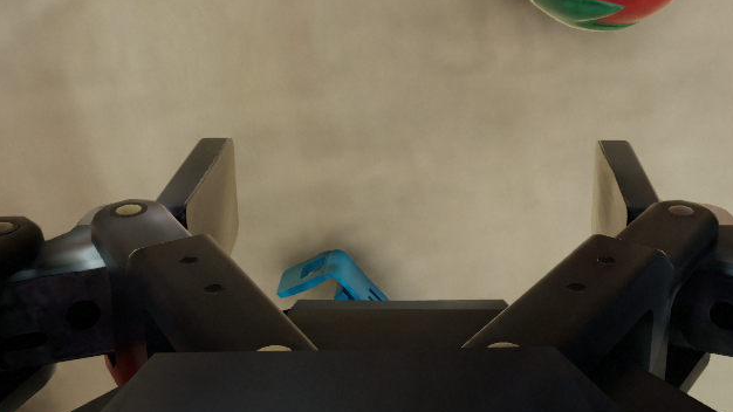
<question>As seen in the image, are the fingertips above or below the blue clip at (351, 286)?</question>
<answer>above</answer>
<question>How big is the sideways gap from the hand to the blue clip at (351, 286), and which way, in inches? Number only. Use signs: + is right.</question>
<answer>-0.6</answer>
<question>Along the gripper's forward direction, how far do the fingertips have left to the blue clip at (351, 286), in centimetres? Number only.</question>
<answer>1.4</answer>
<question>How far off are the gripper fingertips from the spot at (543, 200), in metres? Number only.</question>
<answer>0.044</answer>
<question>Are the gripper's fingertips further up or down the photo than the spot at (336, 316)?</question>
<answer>up</answer>
